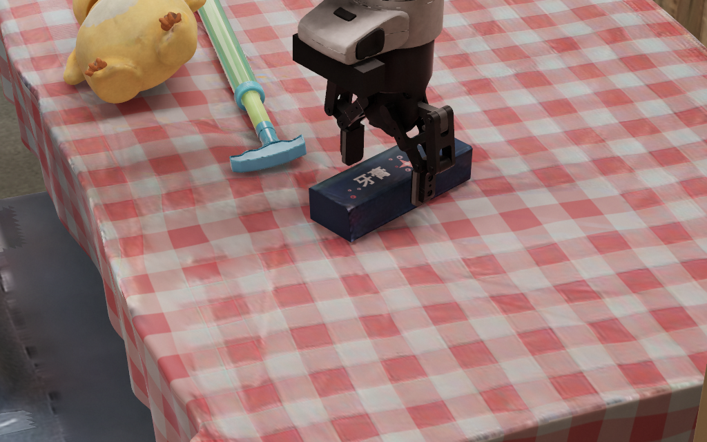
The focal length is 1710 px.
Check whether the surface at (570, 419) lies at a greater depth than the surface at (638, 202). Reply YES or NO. NO
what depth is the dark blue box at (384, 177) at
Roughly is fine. 5 ft
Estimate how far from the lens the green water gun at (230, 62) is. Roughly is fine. 6 ft
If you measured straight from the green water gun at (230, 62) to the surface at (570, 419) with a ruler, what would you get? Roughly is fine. 2 ft
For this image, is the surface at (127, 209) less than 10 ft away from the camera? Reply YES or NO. YES
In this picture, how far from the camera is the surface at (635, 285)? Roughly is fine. 5 ft
